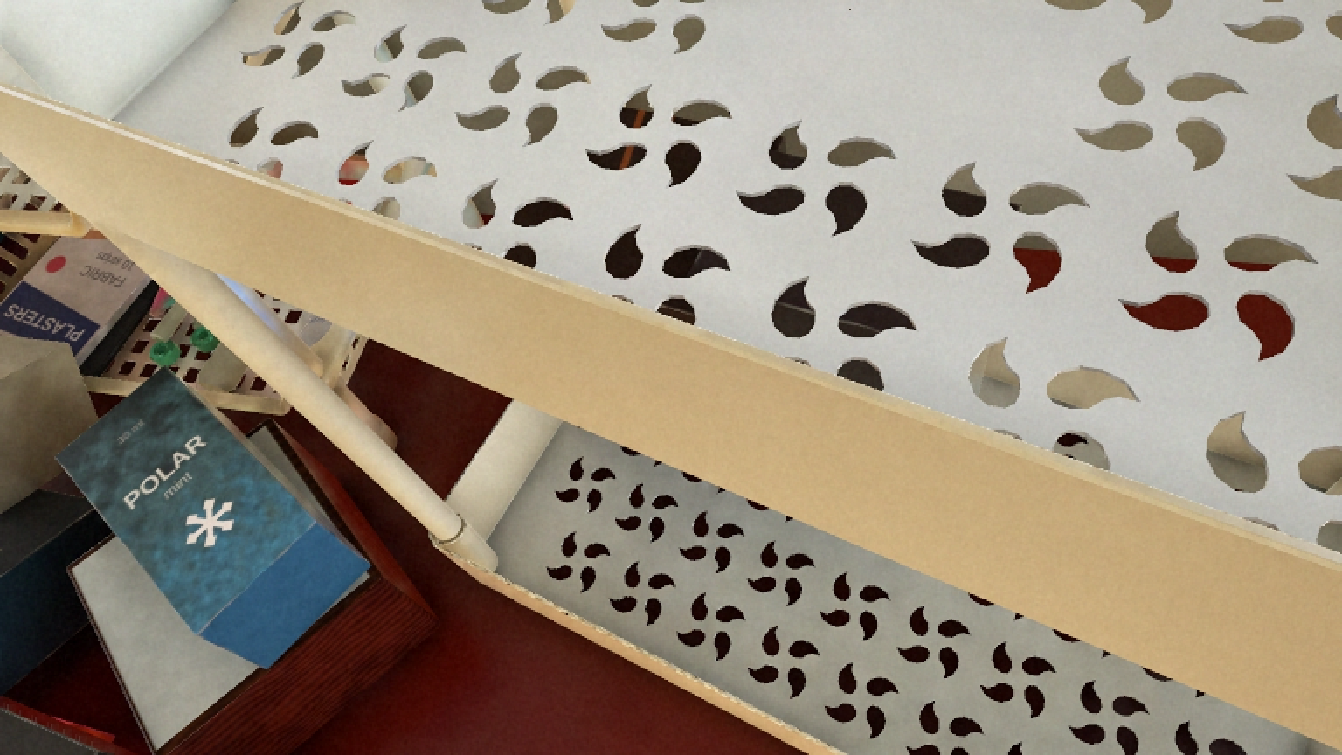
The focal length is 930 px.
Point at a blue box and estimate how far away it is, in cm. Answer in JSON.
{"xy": [268, 544], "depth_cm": 33.8}
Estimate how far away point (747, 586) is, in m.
0.410
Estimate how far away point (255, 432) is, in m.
0.426
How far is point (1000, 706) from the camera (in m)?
0.367
